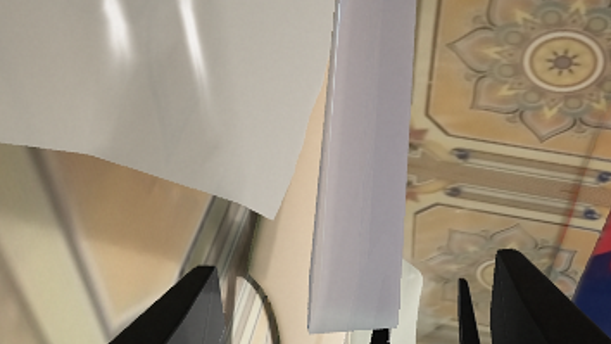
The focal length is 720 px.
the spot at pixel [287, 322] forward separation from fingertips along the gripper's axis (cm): 21.5
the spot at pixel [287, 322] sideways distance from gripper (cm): 4.7 to the left
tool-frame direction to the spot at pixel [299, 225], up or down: down
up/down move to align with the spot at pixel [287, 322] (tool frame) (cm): 23.2 down
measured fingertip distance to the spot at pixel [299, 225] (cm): 29.9
